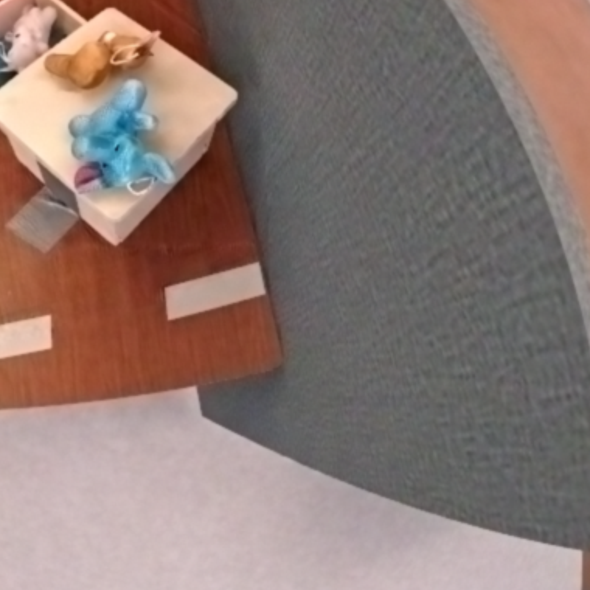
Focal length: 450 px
Query: Would you say the plush bunny toy @ column 33, row 44 sits under 70 centimeters away from the camera? Write 1 for yes and 0 for no.
Result: 1
Query: quick check: pixel column 14, row 342 or the blue plush toy @ column 115, row 154 closer to cam?
Result: the blue plush toy @ column 115, row 154
Query: If I'm looking through this camera, how far away is pixel column 124, row 126?
Result: 26.4 centimeters
Query: Which one is closer to the lens, the brown plush toy @ column 132, row 55 or pixel column 215, row 300, in this image?
Result: the brown plush toy @ column 132, row 55
